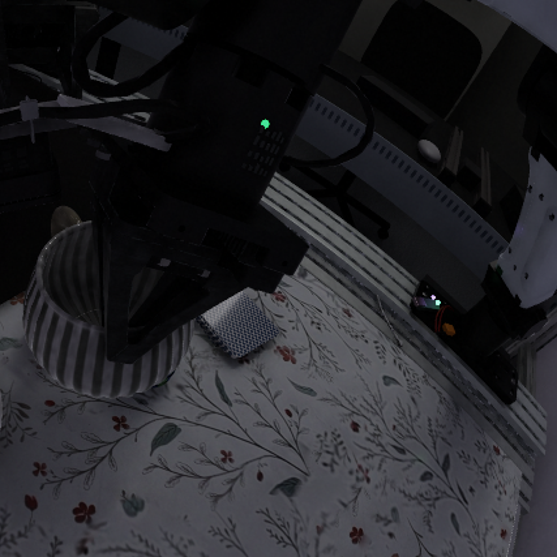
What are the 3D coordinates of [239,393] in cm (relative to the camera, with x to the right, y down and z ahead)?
(-3.3, 10.0, 40.1)

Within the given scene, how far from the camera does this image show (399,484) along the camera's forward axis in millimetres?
424

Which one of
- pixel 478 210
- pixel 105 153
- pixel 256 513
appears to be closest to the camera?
pixel 105 153

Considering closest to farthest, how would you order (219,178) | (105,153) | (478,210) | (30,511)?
(105,153) → (219,178) → (30,511) → (478,210)

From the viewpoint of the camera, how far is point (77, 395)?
1.069 feet

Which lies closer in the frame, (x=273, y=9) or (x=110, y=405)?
(x=273, y=9)

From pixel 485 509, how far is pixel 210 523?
1.131 feet

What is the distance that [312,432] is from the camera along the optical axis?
0.41 m

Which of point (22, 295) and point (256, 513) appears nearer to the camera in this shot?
point (256, 513)

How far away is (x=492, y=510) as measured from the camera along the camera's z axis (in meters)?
0.47

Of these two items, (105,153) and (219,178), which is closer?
(105,153)

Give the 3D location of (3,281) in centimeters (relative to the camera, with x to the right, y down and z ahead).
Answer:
(-23.6, -0.6, 35.9)

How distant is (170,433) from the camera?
13.49 inches

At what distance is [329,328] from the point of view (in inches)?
20.39

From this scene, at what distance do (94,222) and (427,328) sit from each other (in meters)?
0.48

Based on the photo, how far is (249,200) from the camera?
0.618 feet

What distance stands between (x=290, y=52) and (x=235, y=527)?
311 millimetres

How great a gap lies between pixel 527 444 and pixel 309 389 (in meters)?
0.37

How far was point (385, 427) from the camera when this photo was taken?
46.3 cm

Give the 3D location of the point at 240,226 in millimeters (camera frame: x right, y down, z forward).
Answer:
(-12, -18, 162)

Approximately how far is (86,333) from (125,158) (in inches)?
3.52

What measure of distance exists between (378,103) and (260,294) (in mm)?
830

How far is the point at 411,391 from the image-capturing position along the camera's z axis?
20.46 inches
